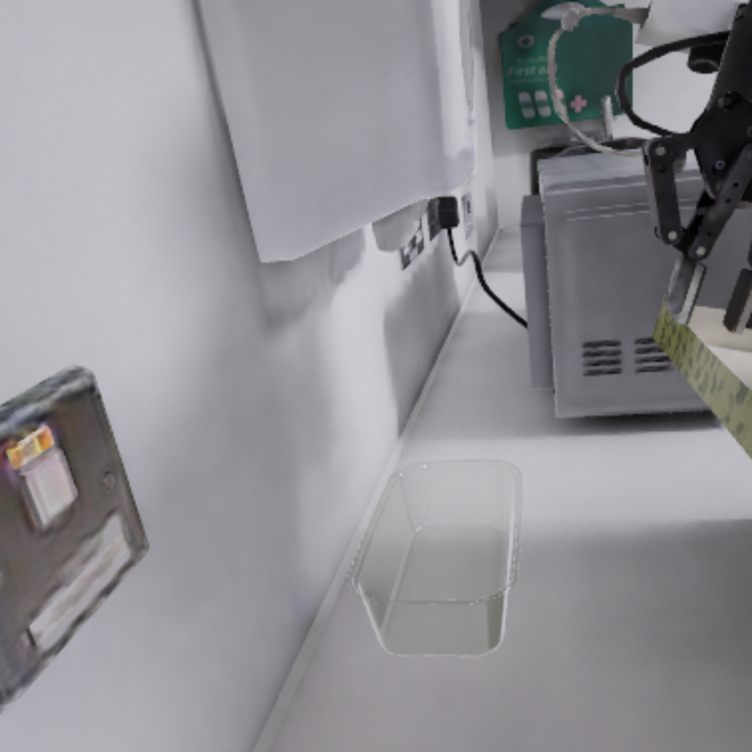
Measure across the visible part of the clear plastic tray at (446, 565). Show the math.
Physical span ≈ 10.9 cm
Edges: (354, 558), (518, 558)
Apparent span = 518 - 354 = 164 px
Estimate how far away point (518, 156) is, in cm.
206.7
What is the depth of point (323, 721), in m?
0.399
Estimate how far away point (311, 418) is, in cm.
49.4
